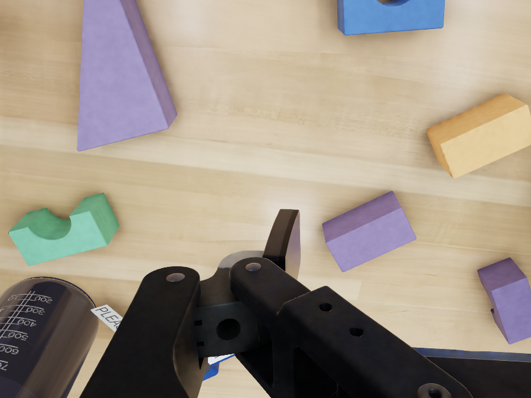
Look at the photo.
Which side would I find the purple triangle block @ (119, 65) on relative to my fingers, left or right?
Pretty sure it's left.
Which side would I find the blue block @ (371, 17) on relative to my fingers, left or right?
Pretty sure it's left.
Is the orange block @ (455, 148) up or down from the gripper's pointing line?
It's down.
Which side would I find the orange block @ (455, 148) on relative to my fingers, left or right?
Pretty sure it's right.
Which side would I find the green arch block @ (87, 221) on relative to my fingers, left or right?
Pretty sure it's left.
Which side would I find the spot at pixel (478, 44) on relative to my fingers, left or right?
Pretty sure it's right.
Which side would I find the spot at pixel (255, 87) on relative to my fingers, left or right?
Pretty sure it's left.
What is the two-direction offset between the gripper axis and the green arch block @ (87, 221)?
The gripper should go 243 mm to the left and 95 mm down.
